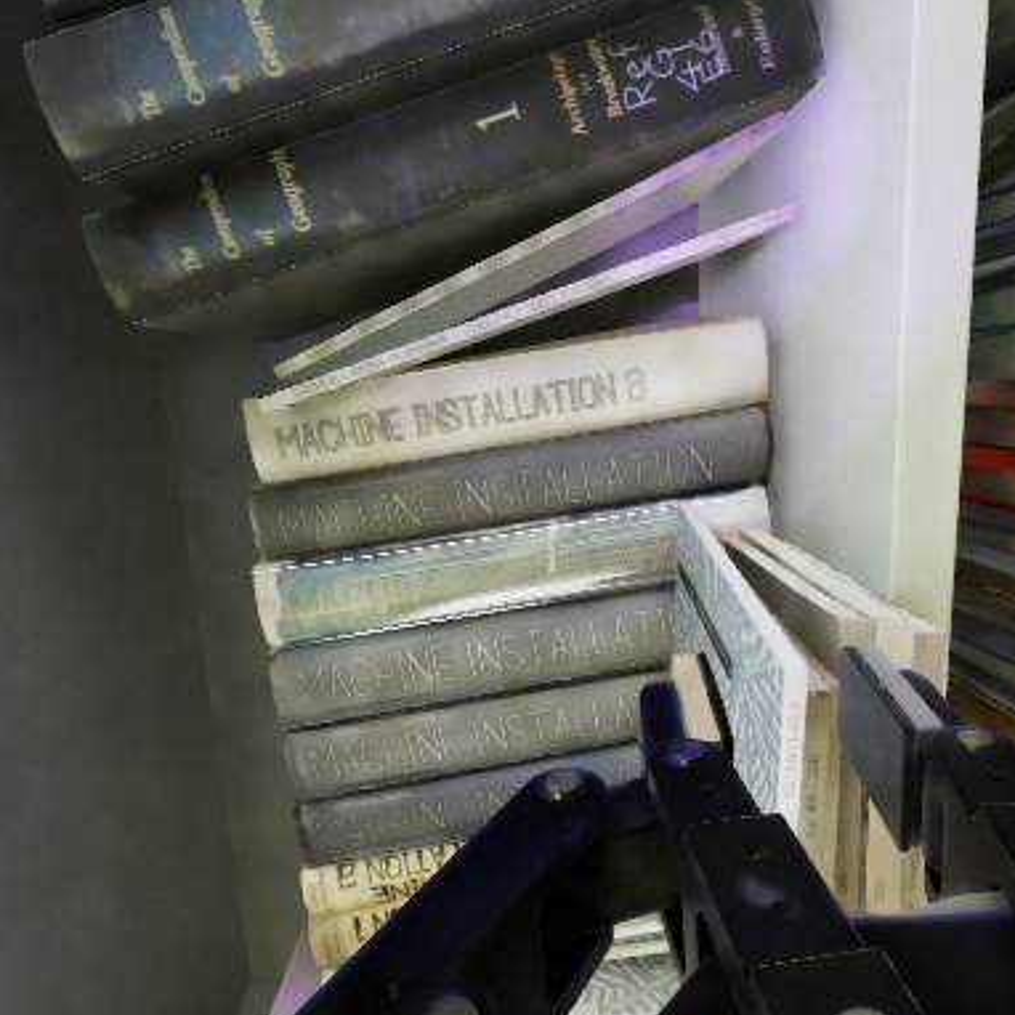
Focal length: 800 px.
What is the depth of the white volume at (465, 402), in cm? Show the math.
True span: about 25.3 cm
Opposite edges: (247, 440), (767, 351)
Apparent span = sqrt((767 - 247)^2 + (440 - 351)^2) = 528 px
Depth = focal length * true span / apparent span = 800 * 25.3 / 528 = 38.3 cm
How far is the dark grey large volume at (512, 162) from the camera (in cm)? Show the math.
True span: about 28.3 cm
Opposite edges: (114, 304), (823, 52)
Apparent span = sqrt((823 - 114)^2 + (304 - 52)^2) = 752 px
Depth = focal length * true span / apparent span = 800 * 28.3 / 752 = 30.1 cm
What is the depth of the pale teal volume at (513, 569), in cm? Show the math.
True span: about 4.1 cm
Opposite edges: (508, 526), (519, 607)
Apparent span = sqrt((519 - 508)^2 + (607 - 526)^2) = 82 px
Depth = focal length * true span / apparent span = 800 * 4.1 / 82 = 40.0 cm
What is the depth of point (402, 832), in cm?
42.9
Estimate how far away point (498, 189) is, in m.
0.31
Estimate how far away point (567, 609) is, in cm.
40.9
